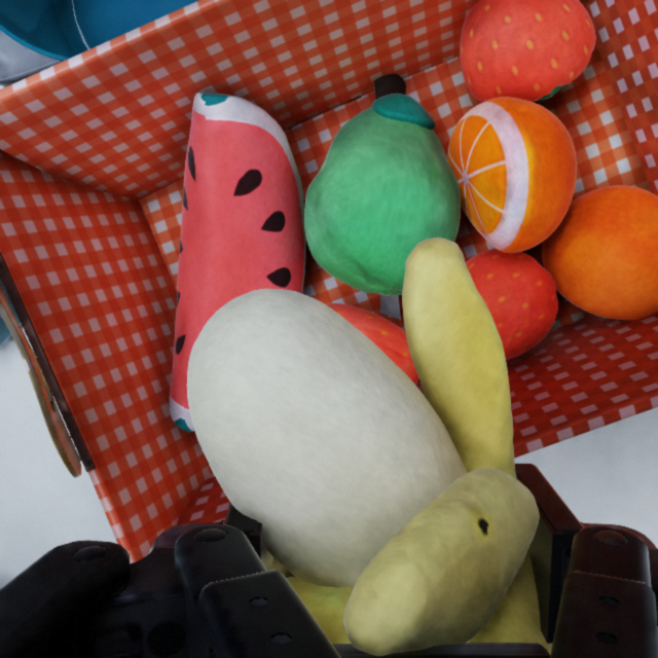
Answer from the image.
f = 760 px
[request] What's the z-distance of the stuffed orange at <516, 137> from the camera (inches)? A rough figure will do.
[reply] Roughly 11 in from the viewpoint.
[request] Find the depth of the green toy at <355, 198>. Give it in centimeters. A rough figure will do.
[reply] Maybe 28 cm.
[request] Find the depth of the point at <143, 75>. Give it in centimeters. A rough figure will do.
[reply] It's roughly 27 cm from the lens.
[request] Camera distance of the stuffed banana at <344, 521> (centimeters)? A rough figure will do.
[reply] Its depth is about 13 cm.
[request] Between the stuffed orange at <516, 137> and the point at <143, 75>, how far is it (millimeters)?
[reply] Roughly 134 mm.
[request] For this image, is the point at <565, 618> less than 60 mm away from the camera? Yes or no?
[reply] No.
